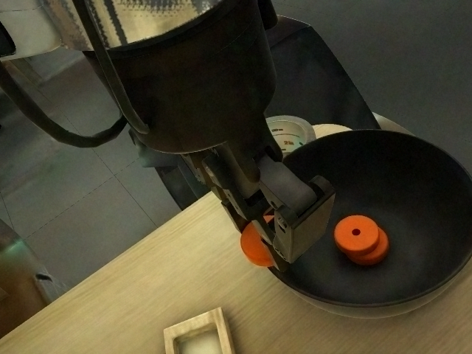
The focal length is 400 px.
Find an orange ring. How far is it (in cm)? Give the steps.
Location: (363, 239)
Edges: (334, 236), (379, 236)
Apparent size = 379 - 334 = 45 px
Actual size: about 3.7 cm
Depth = focal length * actual size / apparent size = 400 * 3.7 / 45 = 32.9 cm
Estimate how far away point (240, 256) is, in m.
0.391
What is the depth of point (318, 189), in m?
0.174
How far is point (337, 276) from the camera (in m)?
0.342
